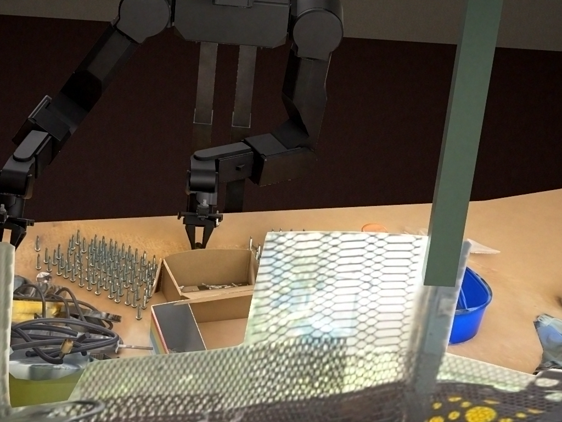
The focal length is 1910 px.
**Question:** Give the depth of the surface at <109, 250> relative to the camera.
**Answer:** about 4.4 meters

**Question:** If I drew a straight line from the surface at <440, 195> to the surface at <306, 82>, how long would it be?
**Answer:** about 1.0 meters

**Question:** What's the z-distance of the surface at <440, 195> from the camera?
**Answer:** about 3.5 meters

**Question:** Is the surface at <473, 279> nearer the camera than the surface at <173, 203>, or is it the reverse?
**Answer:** the surface at <473, 279>

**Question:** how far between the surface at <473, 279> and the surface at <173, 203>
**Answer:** about 1.9 meters

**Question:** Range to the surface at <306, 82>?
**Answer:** about 4.5 meters

